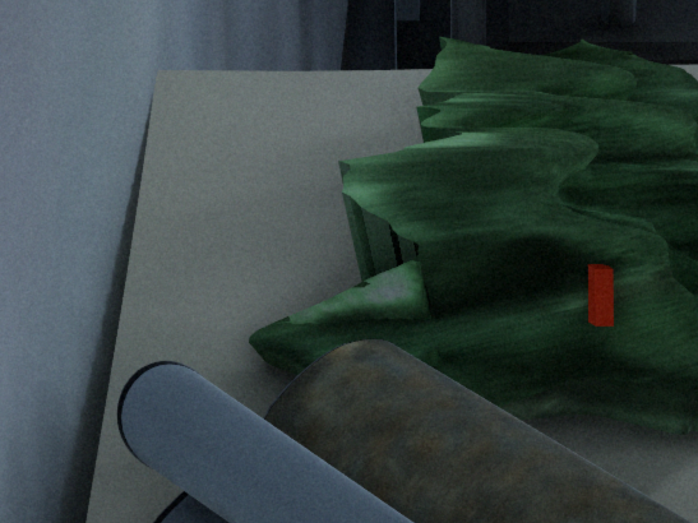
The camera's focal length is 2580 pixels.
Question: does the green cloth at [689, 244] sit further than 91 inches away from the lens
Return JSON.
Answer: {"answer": false}

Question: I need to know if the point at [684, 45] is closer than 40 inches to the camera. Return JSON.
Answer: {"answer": false}

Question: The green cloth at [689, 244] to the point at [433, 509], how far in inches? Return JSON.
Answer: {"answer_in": 9.0}

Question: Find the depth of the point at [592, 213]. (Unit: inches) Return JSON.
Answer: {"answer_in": 43.2}

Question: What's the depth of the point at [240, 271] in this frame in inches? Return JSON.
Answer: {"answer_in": 45.5}

